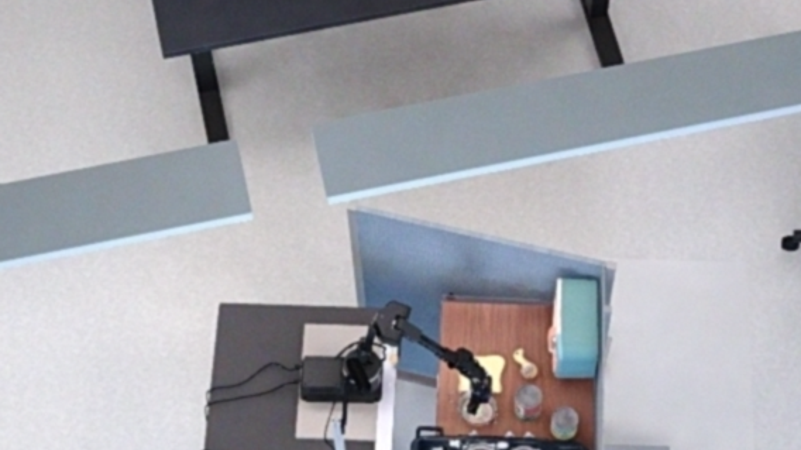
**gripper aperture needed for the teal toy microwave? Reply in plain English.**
Roughly 0.12 m.

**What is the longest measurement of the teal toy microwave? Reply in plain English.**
0.25 m, roughly.

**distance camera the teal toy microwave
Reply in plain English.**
It's about 4.47 m away.

